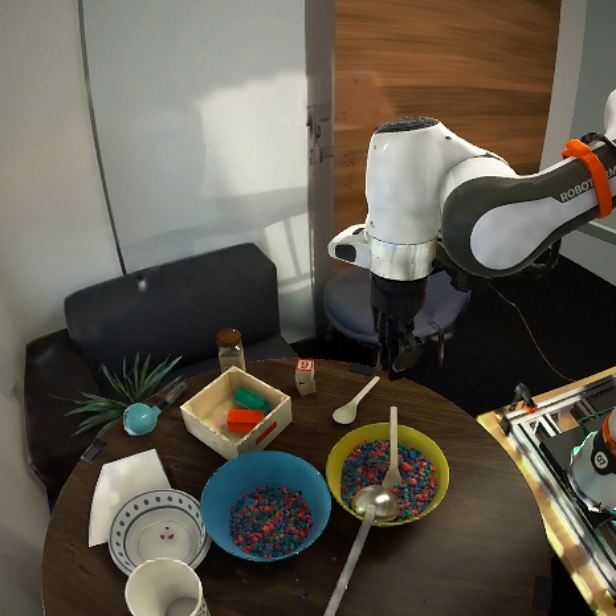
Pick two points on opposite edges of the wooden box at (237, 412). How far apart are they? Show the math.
Physical size ~ 14.3 cm
Endpoints: (206, 443), (266, 384)
Apparent size = sqrt((266 - 206)**2 + (443 - 384)**2) = 84 px
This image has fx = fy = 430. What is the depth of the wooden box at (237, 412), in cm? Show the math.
Depth = focal length * physical size / apparent size = 430 * 14.3 / 84 = 73.2 cm
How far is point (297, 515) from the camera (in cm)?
56.0
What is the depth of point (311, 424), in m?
0.725
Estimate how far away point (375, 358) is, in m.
2.407
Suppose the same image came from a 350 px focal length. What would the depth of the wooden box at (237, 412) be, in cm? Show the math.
Depth = focal length * physical size / apparent size = 350 * 14.3 / 84 = 59.6 cm
